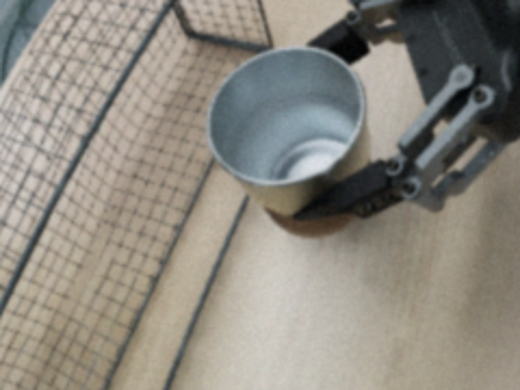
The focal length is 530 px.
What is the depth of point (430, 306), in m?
0.296
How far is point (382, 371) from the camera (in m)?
0.285
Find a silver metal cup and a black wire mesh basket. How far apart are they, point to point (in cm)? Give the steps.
Silver metal cup: pixel (313, 118), depth ≈ 30.9 cm
Black wire mesh basket: pixel (248, 44), depth ≈ 42.6 cm
Difference across the image ≈ 8.2 cm
Depth difference = 42.6 - 30.9 = 11.7 cm
Distance = √(difference across the image² + depth difference²) = √(8.2² + 11.7²) = 14.3 cm
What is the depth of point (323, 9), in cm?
43.0
